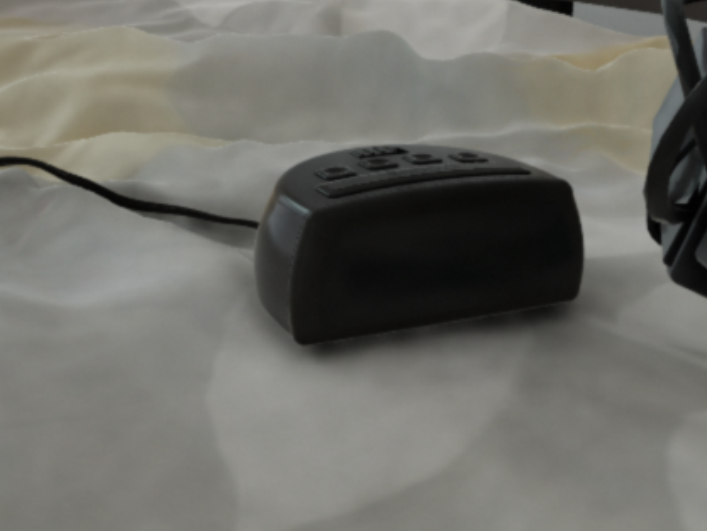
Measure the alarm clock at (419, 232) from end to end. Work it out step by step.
True size ≈ 10.1 cm
Opposite edges: (252, 259), (578, 207)
Apparent size = √((578 - 252)² + (259 - 207)²) = 330 px
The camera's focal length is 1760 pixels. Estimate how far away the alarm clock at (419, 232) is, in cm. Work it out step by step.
Depth = focal length · true size / apparent size = 1760 · 10.1 / 330 = 53.9 cm
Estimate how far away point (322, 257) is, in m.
0.504
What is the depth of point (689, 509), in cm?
45.0
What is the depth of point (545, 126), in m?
0.746
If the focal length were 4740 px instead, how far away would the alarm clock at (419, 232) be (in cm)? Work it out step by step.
Depth = focal length · true size / apparent size = 4740 · 10.1 / 330 = 145.1 cm
